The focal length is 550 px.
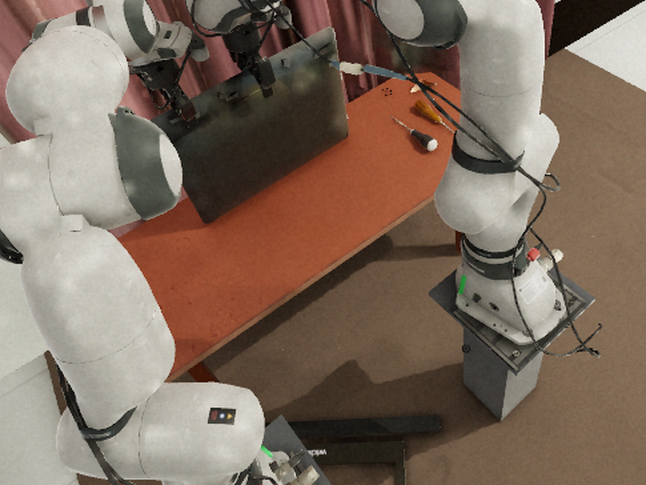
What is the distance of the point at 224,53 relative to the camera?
132.2 centimetres

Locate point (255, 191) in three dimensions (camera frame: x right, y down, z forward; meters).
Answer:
(-0.168, -0.132, 1.388)

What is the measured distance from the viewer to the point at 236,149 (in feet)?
4.122

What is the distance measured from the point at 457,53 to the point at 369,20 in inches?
16.22

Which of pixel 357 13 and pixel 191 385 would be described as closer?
pixel 191 385

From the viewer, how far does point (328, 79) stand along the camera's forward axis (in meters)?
1.278

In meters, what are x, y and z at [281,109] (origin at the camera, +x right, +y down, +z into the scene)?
(-0.094, -0.308, 1.255)

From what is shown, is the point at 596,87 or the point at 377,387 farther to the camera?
the point at 596,87

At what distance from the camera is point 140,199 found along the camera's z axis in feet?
1.852

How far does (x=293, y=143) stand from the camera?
1.349 meters

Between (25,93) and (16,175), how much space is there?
8.5 cm

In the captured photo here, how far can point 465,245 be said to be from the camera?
1.015 metres

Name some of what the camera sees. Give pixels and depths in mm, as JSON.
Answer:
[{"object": "long black bar", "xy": [356, 427], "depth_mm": 1498}]

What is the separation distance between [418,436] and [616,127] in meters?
1.330

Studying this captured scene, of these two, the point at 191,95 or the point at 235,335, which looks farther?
the point at 191,95

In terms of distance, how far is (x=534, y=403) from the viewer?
4.777 ft

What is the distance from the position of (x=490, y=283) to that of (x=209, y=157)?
65.5cm

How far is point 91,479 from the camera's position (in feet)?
5.218
